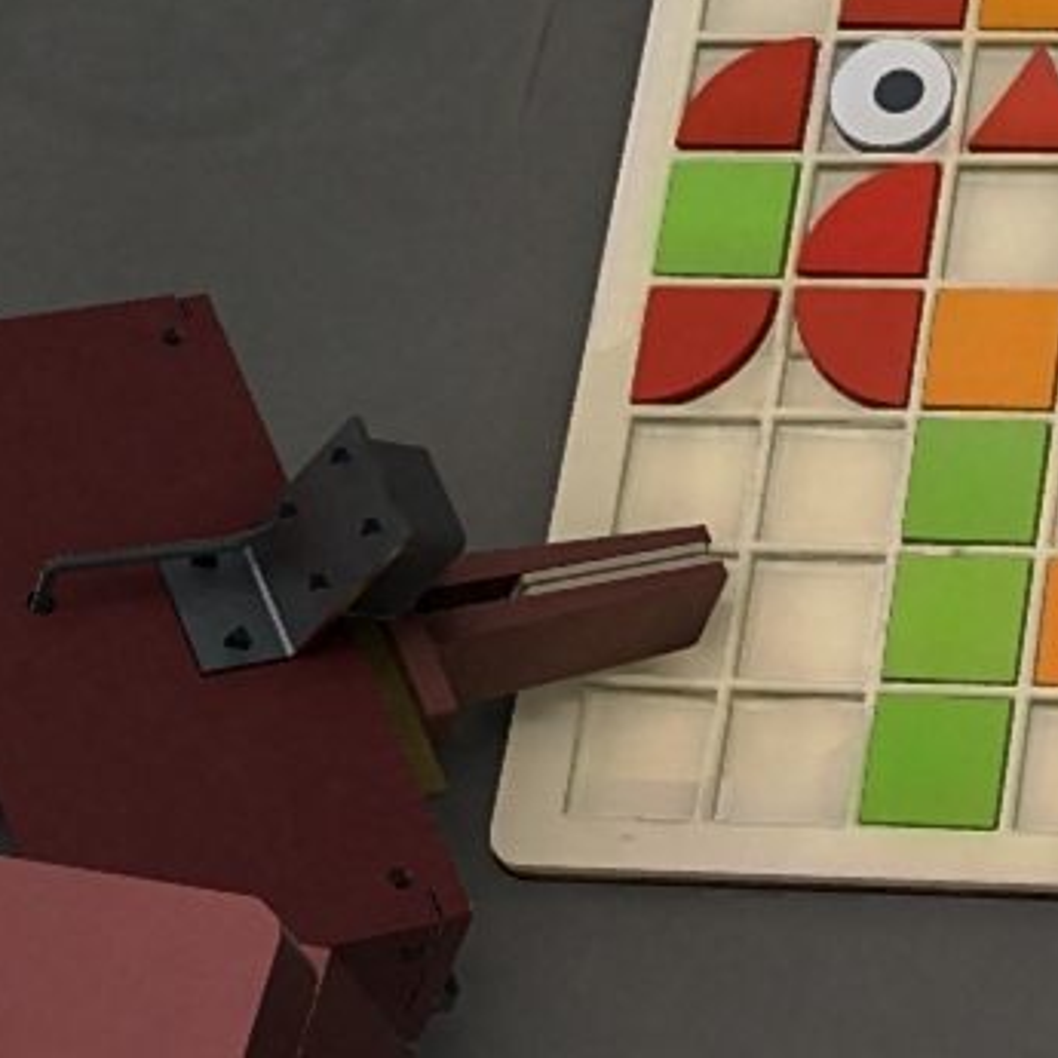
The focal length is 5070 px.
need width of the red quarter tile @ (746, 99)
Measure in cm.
2.4 centimeters

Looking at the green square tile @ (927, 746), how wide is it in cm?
2.6 centimeters

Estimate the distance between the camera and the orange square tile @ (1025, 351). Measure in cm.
98.1 centimeters

